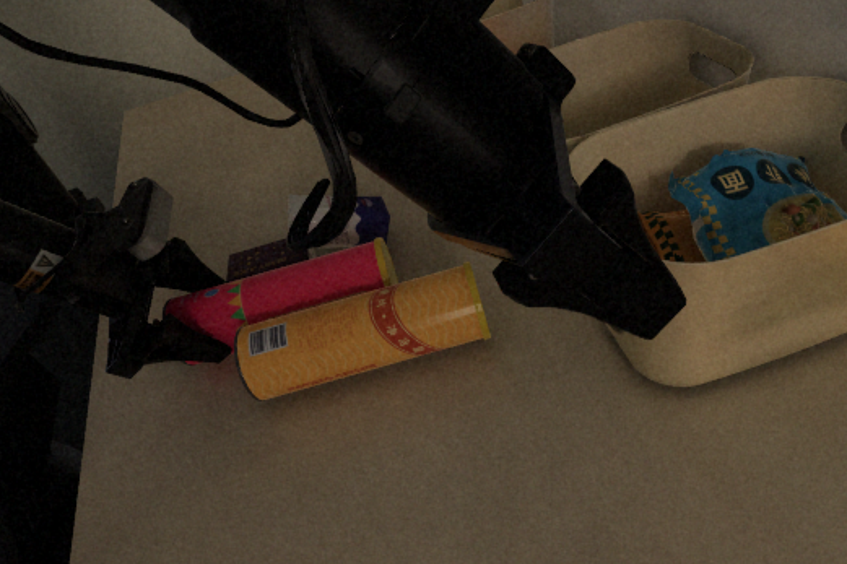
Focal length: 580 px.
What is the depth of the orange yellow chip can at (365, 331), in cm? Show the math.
Real size ~ 20.0 cm
Edges: (237, 368), (472, 301)
Apparent size = sqrt((472 - 237)**2 + (368 - 301)**2) = 244 px
Distance = focal length * real size / apparent size = 580 * 20.0 / 244 = 47.5 cm
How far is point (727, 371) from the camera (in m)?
0.440
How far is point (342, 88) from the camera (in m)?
0.172
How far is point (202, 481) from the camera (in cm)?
47.1
